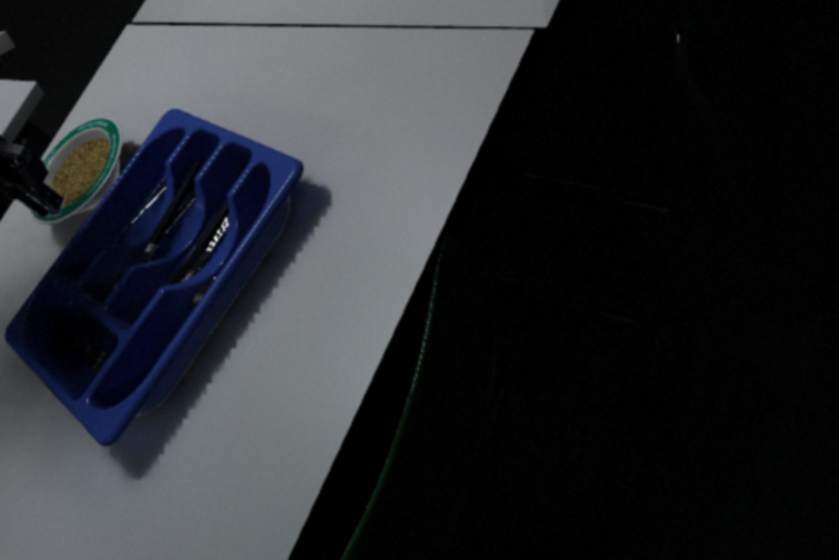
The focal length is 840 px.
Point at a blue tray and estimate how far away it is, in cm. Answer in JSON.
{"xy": [156, 312], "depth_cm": 89.3}
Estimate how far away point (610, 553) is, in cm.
127.5
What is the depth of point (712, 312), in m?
1.379
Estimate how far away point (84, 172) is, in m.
1.129
